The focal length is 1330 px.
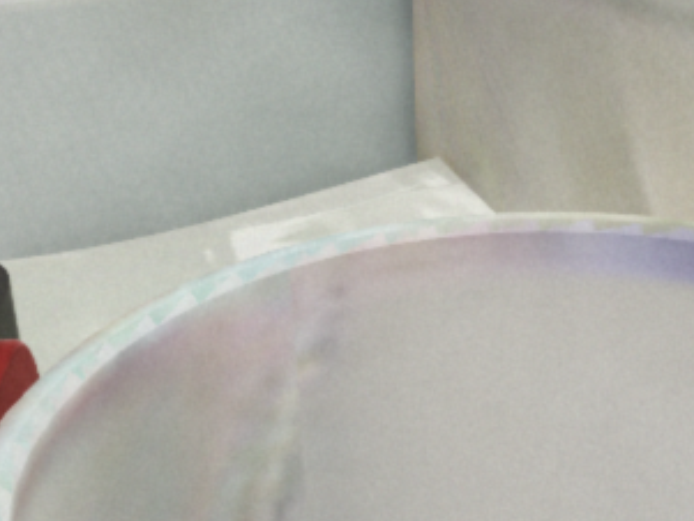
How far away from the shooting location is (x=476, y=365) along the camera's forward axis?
0.139 meters

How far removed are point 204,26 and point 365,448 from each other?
1.367 ft

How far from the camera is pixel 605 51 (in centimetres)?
45.1

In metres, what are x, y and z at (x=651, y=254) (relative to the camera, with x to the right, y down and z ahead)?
(0.031, -0.001, 0.132)

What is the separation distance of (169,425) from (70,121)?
42.1 cm

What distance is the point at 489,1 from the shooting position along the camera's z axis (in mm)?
510

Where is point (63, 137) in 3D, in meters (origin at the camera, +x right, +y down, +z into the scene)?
(-0.109, -0.048, 0.529)

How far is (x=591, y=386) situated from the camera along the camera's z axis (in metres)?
0.140

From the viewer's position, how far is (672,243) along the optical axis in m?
0.130

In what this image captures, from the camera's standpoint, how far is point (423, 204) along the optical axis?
0.533 meters

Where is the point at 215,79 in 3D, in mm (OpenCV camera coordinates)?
(-53, -73, 547)

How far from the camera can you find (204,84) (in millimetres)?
546

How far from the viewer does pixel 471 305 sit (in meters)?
0.137

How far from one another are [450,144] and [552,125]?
0.079 m

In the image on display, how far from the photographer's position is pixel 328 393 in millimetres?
135

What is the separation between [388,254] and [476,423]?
0.023 m
